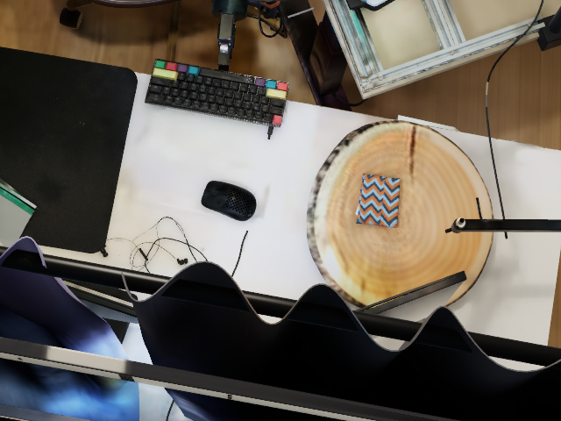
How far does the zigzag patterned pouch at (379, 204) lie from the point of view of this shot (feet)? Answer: 8.6 feet
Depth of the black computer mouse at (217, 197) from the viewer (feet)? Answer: 8.8 feet
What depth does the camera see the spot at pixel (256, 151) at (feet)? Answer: 9.0 feet
